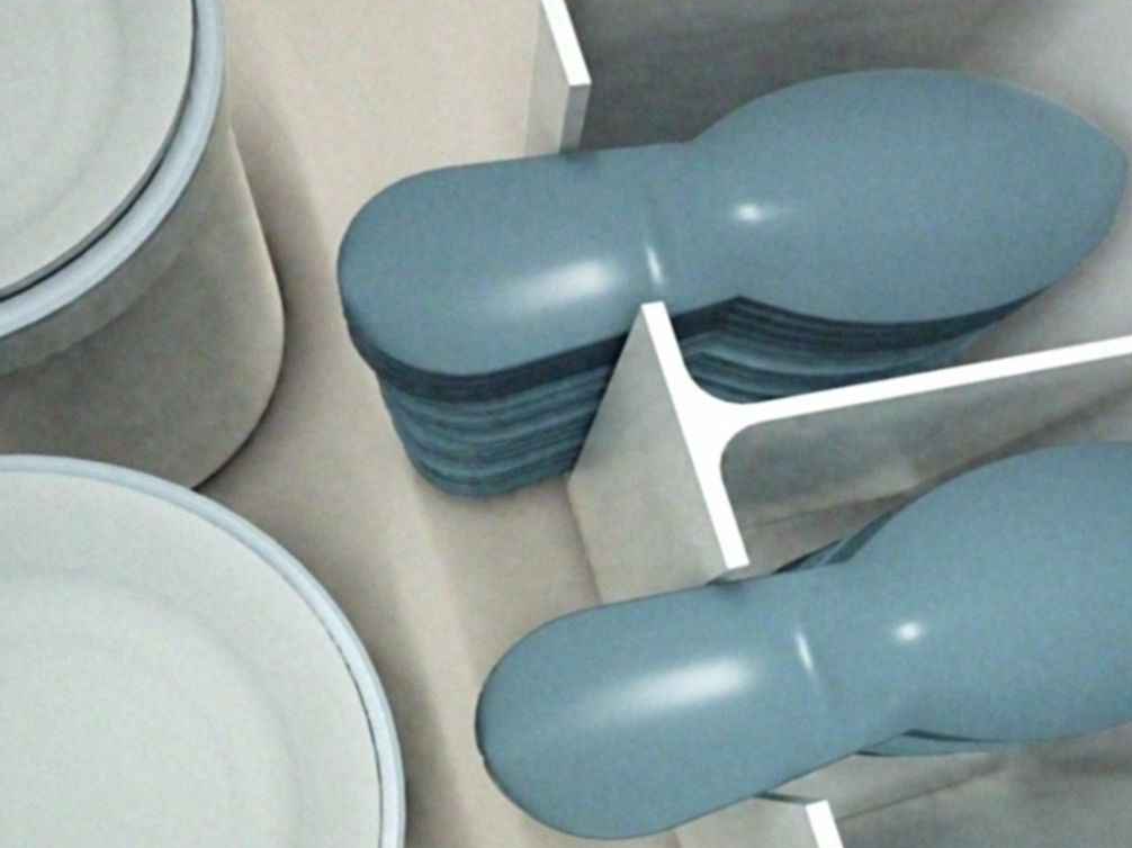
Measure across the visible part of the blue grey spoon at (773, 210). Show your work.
Actual size ≈ 14.7 cm
Endpoints: (336, 263), (1127, 168)
Size in the image = √((1127 - 336)² + (263 - 168)²) = 797 px
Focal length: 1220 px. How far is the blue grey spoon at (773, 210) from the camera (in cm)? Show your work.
Distance = focal length × actual size / size in the image = 1220 × 14.7 / 797 = 22.5 cm
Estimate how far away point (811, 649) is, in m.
0.20
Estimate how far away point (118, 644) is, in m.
0.18
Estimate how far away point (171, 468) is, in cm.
28.4
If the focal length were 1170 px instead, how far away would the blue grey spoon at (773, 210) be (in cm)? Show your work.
Distance = focal length × actual size / size in the image = 1170 × 14.7 / 797 = 21.6 cm
